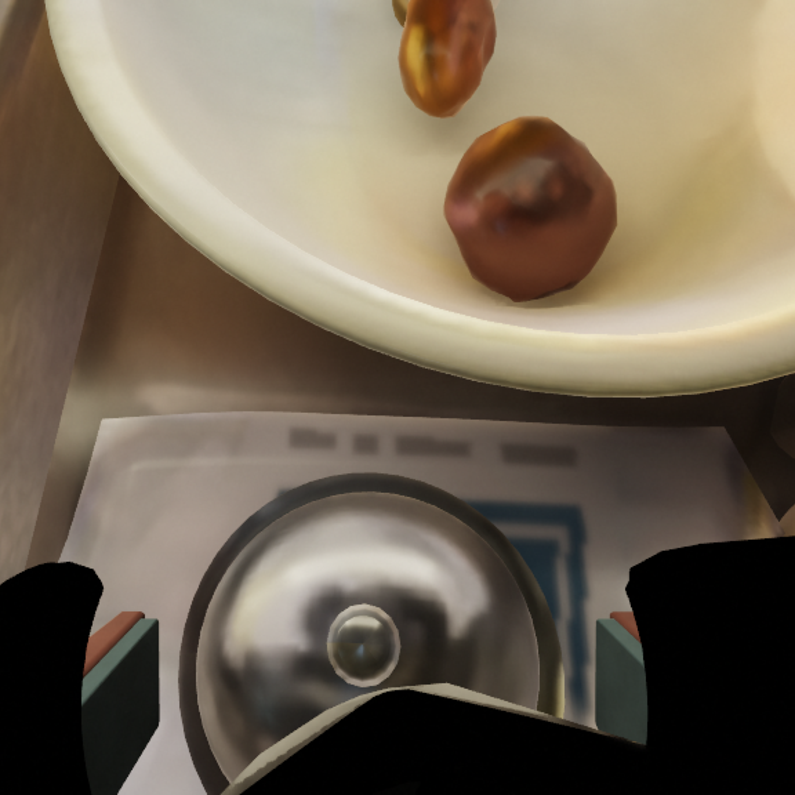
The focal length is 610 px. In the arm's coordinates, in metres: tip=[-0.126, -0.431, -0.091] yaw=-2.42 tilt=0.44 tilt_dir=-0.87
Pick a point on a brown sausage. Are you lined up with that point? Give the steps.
Brown sausage: pixel (458, 36)
Where the gripper would land: (375, 641)
Error right in the picture ≈ 0.029 m
Error up in the picture ≈ 0.178 m
Picture right, in the arm's axes = (cos(yaw), sin(yaw)) = (cos(-2.42), sin(-2.42)) = (-0.751, -0.661)
Picture up, in the arm's axes = (-sin(yaw), cos(yaw)) = (0.661, -0.751)
Move = error right × picture right + error up × picture up = 0.029 × (-0.751, -0.661) + 0.178 × (0.661, -0.751) = (0.096, -0.153) m
Target = tip + move = (-0.126, -0.431) + (0.096, -0.153) = (-0.030, -0.584) m
Length of the move = √(0.096² + (-0.153)²) = 0.181 m
Lined up (within 0.02 m)? 0.181 ≥ 0.02, so no
